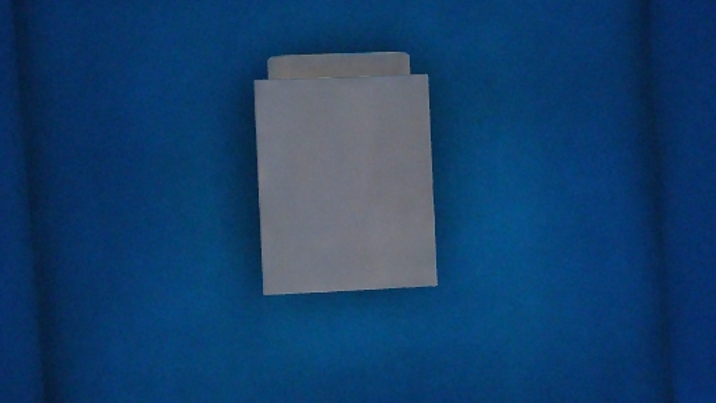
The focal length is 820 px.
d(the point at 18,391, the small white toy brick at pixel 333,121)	7.4 cm
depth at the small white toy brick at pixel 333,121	14.8 cm
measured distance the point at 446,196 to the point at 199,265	5.1 cm
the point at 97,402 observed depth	16.1 cm
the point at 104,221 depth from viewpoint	16.0 cm
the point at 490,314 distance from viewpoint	16.6 cm
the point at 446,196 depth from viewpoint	16.5 cm
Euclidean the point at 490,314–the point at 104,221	7.9 cm
